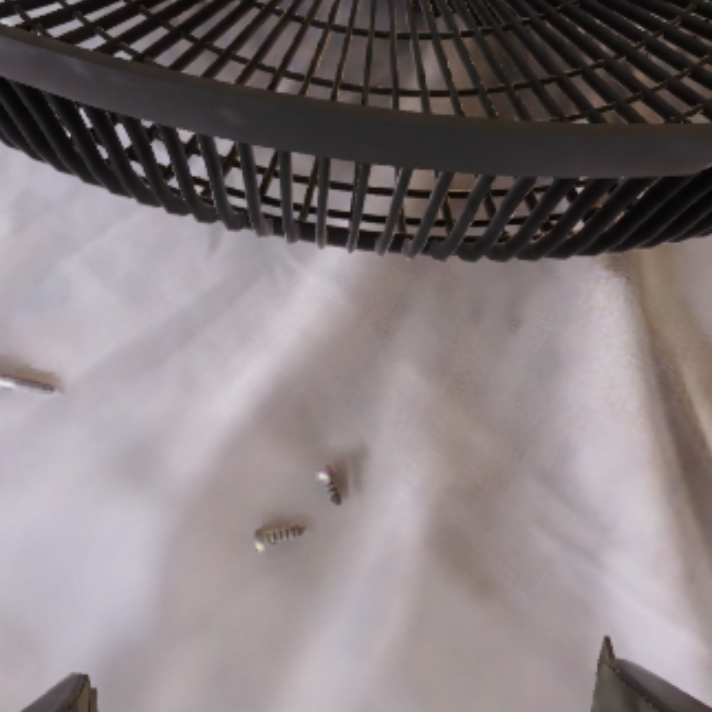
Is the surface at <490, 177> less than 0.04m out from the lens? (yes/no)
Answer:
no
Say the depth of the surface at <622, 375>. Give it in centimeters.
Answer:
15.2
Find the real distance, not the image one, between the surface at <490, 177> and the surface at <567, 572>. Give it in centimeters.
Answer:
10.4
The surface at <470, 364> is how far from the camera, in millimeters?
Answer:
157
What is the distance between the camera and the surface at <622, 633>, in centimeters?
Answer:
13.3
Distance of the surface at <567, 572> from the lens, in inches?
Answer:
5.4
